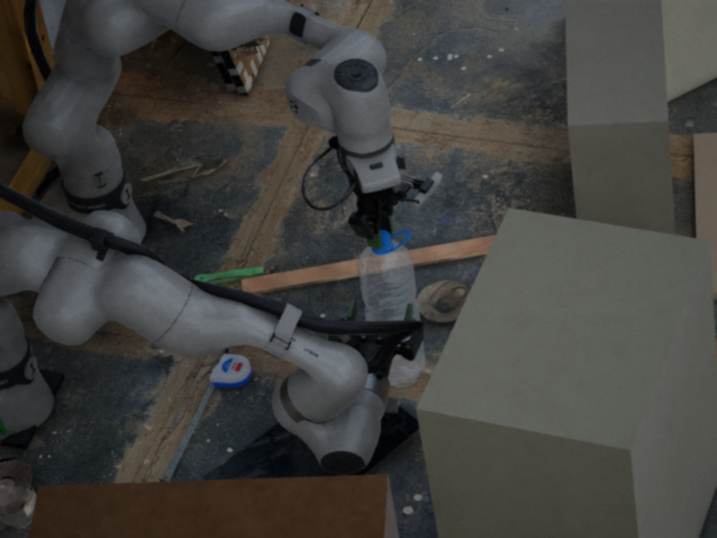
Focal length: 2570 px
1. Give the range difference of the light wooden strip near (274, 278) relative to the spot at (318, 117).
Seen from the camera, the light wooden strip near (274, 278) lies further off than the spot at (318, 117) by about 61 cm.
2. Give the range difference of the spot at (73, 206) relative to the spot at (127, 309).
Seen from the camera, the spot at (73, 206) lies further off than the spot at (127, 309) by about 75 cm.
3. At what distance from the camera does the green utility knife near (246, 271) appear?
The estimated depth of the green utility knife near (246, 271) from the camera is 464 cm.
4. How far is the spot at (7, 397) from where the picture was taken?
Looking through the camera, the spot at (7, 397) is about 437 cm away.
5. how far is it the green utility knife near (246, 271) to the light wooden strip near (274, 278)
distance from the green utility knife near (246, 271) to the light wooden strip near (274, 278) is roughly 6 cm
